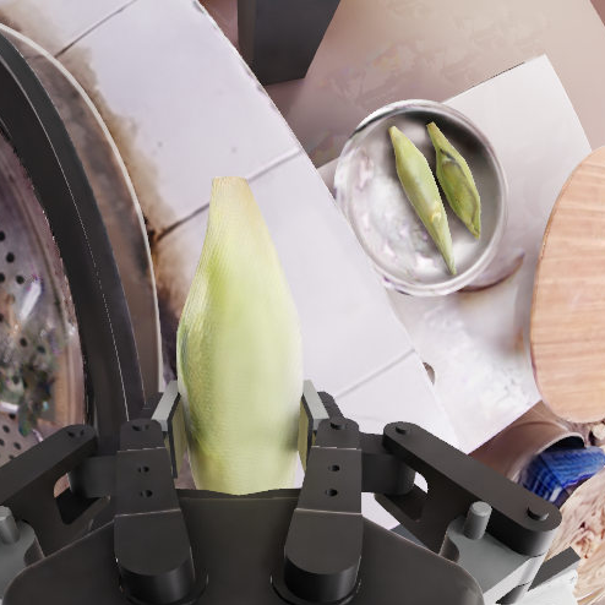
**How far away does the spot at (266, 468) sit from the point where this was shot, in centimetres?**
12.4 cm

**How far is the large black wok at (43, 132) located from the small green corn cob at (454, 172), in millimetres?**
498 mm

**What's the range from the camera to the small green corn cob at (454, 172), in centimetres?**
50.4 cm

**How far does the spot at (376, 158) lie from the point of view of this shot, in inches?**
20.7 in

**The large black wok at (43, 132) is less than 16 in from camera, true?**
yes

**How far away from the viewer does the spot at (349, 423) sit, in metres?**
0.112 m

